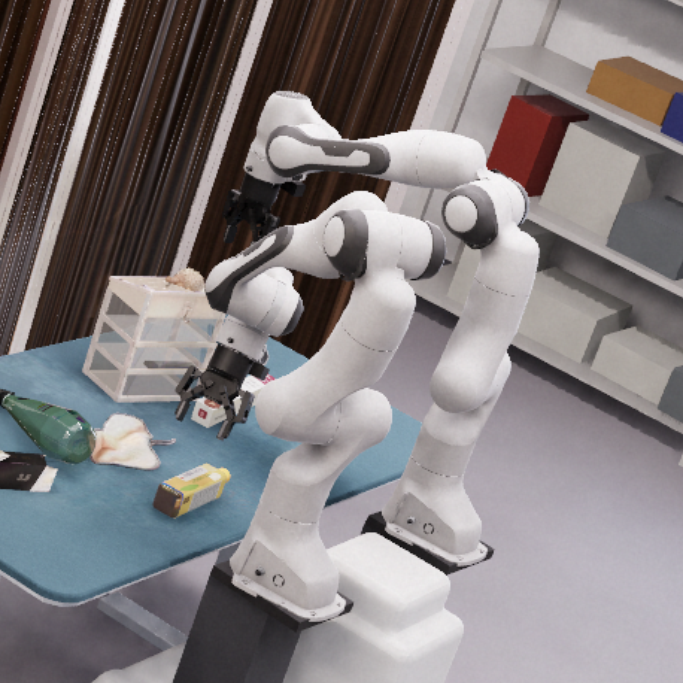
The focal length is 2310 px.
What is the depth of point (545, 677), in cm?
580.3
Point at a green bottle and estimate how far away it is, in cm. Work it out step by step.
Location: (67, 445)
Edges: (32, 441), (65, 408)
Span in pixels = √((65 - 32)² + (441 - 408)²) = 47 px
True span ≈ 8.8 cm
Distance from the camera = focal length · true span / span in pixels = 2310 · 8.8 / 47 = 432.5 cm
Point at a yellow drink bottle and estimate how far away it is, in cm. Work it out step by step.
Location: (202, 477)
Edges: (182, 474), (197, 506)
Span in pixels = √((197 - 182)² + (506 - 474)²) = 35 px
True span ≈ 6.7 cm
Distance from the camera = focal length · true span / span in pixels = 2310 · 6.7 / 35 = 442.2 cm
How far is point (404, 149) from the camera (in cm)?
437.4
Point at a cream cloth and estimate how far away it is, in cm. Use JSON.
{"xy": [130, 445], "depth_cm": 447.0}
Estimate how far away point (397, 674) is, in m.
4.214
